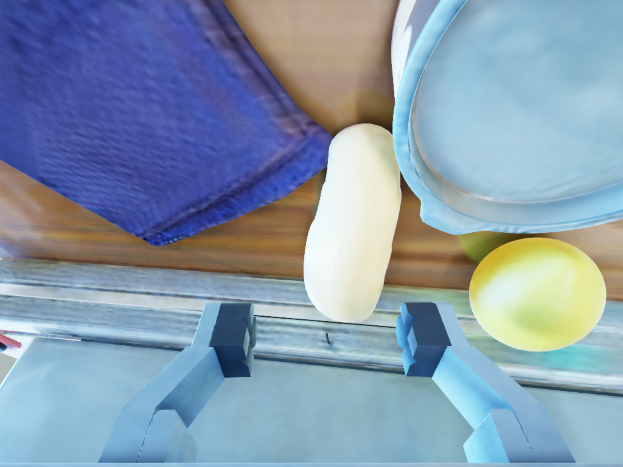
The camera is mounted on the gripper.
Relative to the end effector, the spot at pixel (142, 254) falls on the left.
Of the spot at pixel (61, 211) and the elongated toy food at pixel (331, 256), the one the claw is nearest to is the elongated toy food at pixel (331, 256).
The lateral offset of the spot at pixel (95, 200) from the gripper fingertips is 0.09 m to the left.
